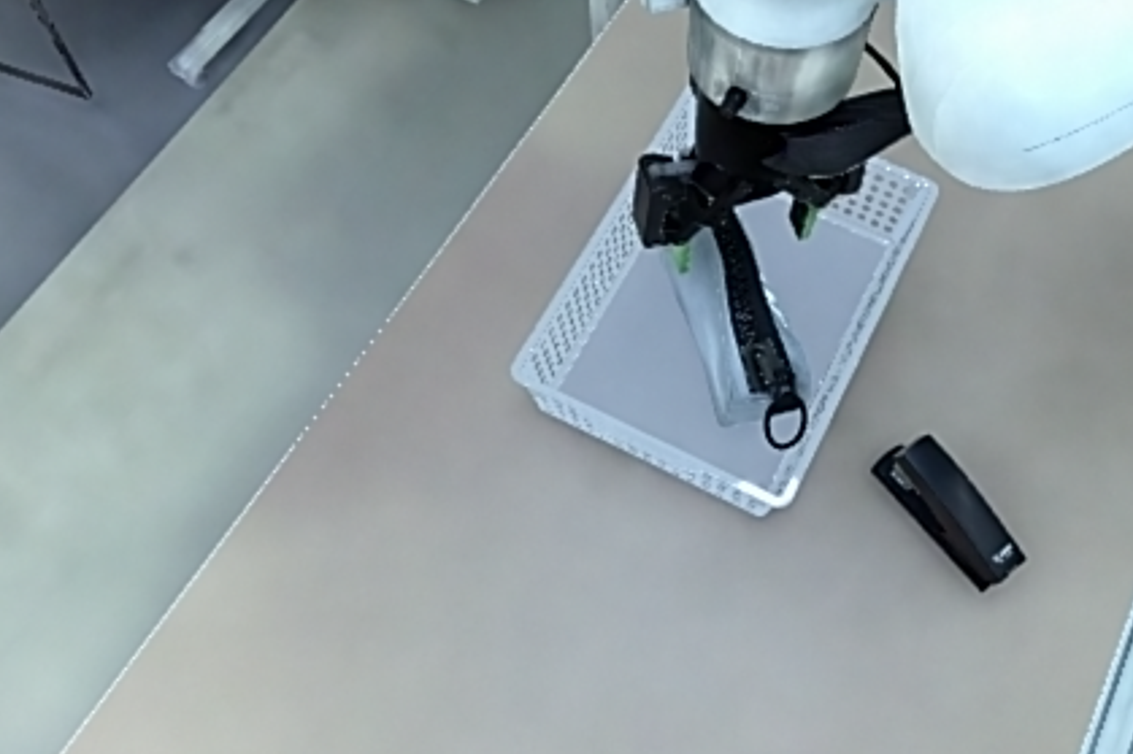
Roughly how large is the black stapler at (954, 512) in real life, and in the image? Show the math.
Actual span ≈ 11.7 cm
Edge pixels: (895, 447), (1009, 572)
Span in pixels = sqrt((1009 - 895)^2 + (572 - 447)^2) = 169 px
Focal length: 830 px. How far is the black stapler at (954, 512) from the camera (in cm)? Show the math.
Distance = focal length * actual span / span in pixels = 830 * 11.7 / 169 = 57.5 cm
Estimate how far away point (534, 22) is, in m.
1.903
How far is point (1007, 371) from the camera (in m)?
0.670
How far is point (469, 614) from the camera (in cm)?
59.4
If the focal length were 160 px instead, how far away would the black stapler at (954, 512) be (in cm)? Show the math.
Distance = focal length * actual span / span in pixels = 160 * 11.7 / 169 = 11.1 cm
